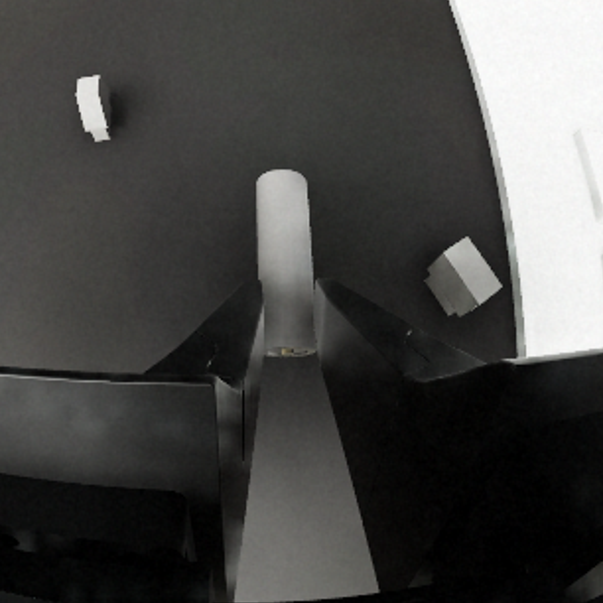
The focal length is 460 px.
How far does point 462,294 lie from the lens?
0.495ft

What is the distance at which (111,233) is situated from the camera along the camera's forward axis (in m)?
0.164

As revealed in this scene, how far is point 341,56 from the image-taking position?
0.202 metres

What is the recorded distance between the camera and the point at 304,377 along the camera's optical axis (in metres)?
0.158

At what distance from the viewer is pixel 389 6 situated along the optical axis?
0.218m

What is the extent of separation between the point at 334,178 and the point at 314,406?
0.089 meters

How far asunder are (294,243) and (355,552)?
10.7 centimetres

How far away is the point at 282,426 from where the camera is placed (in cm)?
15.2

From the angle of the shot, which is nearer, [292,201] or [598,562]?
[598,562]

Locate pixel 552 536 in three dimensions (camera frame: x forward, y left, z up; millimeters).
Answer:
(37, -25, -23)

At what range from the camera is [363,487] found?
0.082 m

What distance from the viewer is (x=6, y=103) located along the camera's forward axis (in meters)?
0.175

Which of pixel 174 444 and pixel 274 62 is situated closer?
pixel 174 444

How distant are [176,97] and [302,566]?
194mm

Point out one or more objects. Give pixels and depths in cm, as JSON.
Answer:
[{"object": "gray block", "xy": [477, 282], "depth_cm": 14.7}, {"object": "small white block", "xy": [99, 107], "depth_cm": 15.7}, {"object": "slim cylinder", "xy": [280, 209], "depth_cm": 12.0}]

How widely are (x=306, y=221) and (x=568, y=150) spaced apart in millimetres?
159

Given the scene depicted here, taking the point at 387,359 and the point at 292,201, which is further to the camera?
the point at 292,201

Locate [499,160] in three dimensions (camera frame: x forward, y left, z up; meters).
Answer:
(0.187, -0.090, 0.060)
